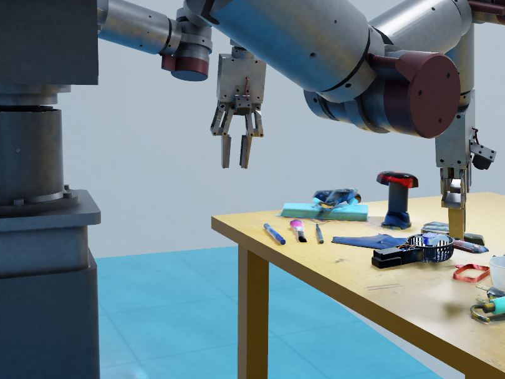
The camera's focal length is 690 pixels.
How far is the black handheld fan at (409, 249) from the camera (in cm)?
104.8
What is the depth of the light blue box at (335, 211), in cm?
134.8
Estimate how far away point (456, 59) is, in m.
0.863
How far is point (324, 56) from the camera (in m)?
0.540
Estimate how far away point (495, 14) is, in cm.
78.2
